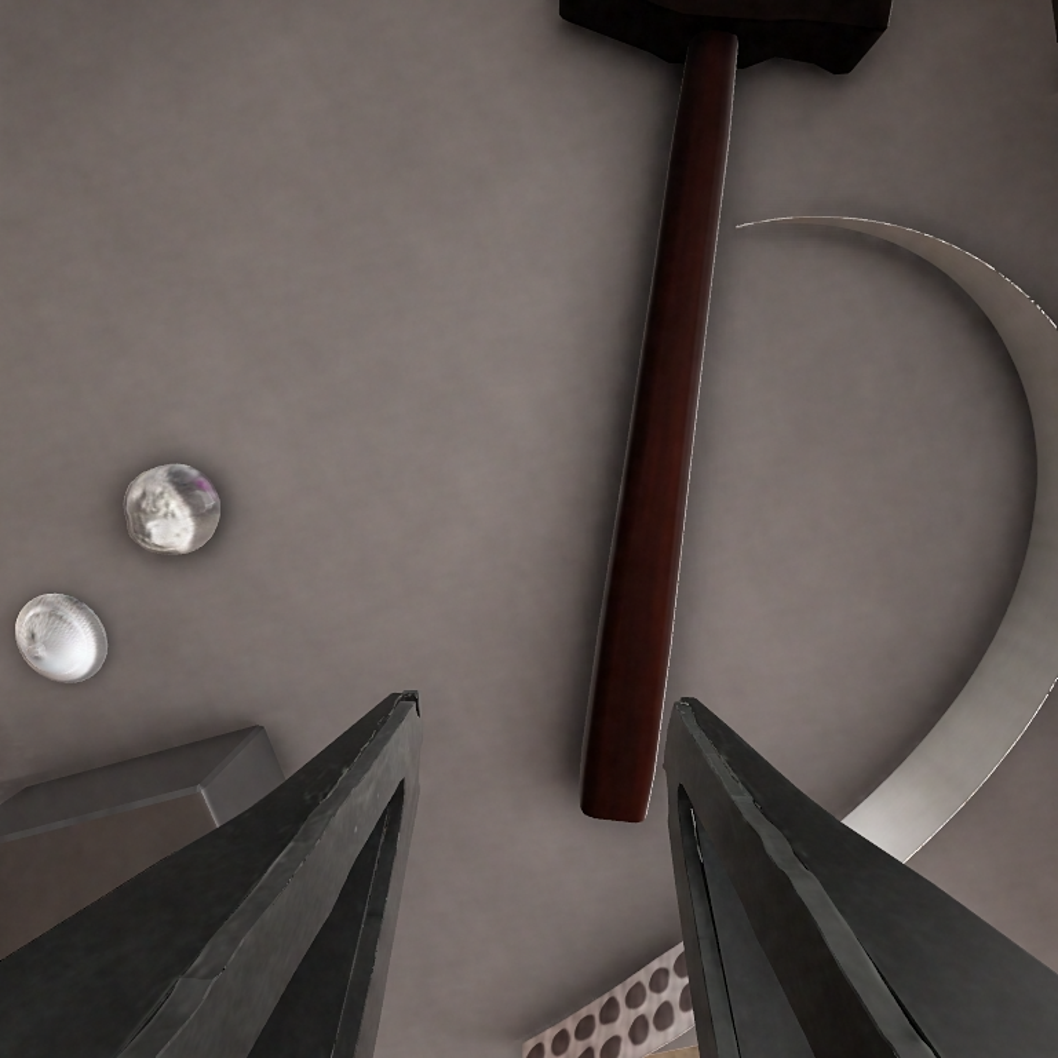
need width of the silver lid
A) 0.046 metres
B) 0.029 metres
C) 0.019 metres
B
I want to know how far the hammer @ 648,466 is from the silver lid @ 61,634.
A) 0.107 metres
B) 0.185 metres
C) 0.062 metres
B
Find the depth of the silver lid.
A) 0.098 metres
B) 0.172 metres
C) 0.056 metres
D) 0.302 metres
B
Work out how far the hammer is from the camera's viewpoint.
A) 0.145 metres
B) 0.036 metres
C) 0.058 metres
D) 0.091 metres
A
